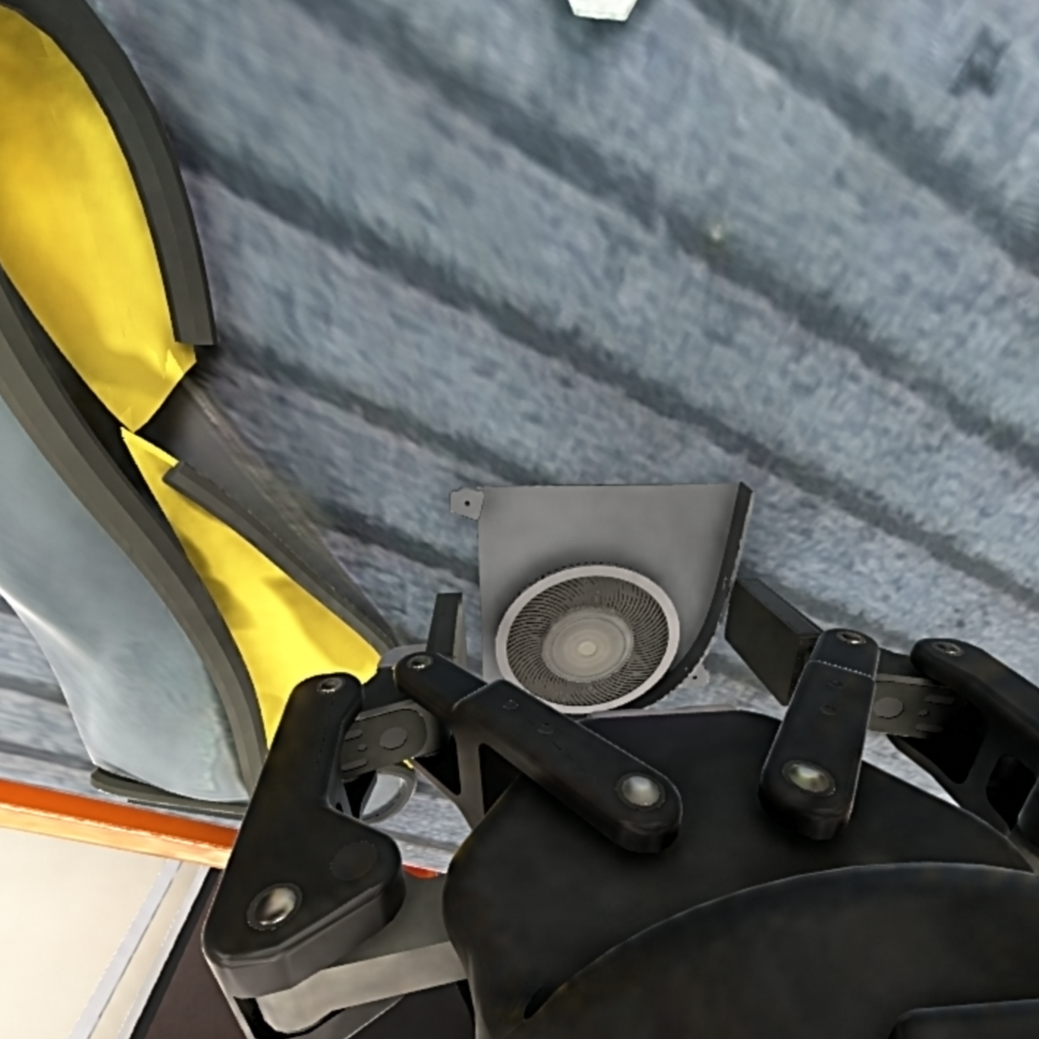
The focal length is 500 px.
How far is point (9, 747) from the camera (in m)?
0.192
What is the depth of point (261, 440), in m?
0.139
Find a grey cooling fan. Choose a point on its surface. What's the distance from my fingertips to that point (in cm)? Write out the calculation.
Where the fingertips would meet: at (592, 594), depth ≈ 17.4 cm
Grey cooling fan: at (611, 606), depth ≈ 16.4 cm
Forward = object depth − fingertip depth = 16.4 − 17.4 = -1.0 cm
Right of the fingertips ≈ 0.6 cm
Down from the fingertips ≈ 0.4 cm
Distance = √(forward² + right² + down²) = √((-1.0)² + 0.6² + 0.4²) = 1.2 cm
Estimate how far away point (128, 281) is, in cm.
11.2
